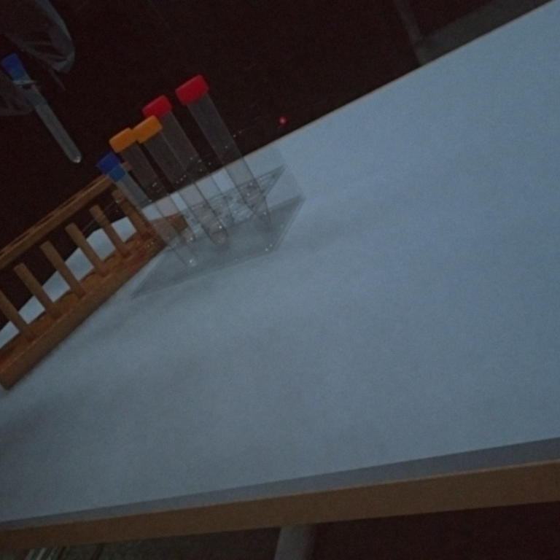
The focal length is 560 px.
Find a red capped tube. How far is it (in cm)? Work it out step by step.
Position in the image: (214, 121)
Edges: (196, 98), (227, 150)
Span in pixels = sqrt((227 - 196)^2 + (150 - 98)^2) = 61 px
True span ≈ 4.1 cm
Distance = focal length * true span / span in pixels = 560 * 4.1 / 61 = 37.6 cm
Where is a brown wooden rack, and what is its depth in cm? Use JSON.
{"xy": [4, 372], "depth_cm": 46.5}
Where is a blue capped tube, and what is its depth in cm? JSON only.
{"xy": [63, 135], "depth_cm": 53.1}
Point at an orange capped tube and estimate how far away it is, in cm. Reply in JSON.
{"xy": [172, 165], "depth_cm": 42.5}
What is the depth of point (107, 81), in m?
1.583
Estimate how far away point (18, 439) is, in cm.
38.0
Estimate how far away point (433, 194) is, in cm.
33.1
